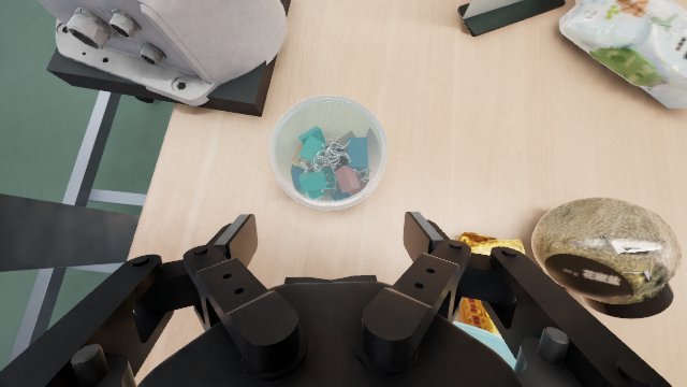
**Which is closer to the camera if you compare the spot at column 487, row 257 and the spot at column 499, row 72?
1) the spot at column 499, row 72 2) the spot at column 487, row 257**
2

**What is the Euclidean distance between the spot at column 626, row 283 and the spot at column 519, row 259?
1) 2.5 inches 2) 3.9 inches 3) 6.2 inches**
3

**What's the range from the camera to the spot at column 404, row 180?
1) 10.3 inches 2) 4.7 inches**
1

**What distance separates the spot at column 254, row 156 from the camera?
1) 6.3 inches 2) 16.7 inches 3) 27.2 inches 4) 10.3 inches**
4

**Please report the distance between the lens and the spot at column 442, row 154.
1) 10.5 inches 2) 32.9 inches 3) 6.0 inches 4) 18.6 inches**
1

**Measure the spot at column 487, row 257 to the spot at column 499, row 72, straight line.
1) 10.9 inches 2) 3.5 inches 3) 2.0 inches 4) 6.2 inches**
1

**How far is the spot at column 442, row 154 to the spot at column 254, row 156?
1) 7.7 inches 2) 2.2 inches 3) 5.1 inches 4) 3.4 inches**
1

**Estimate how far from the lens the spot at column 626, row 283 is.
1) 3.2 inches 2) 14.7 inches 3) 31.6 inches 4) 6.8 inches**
4

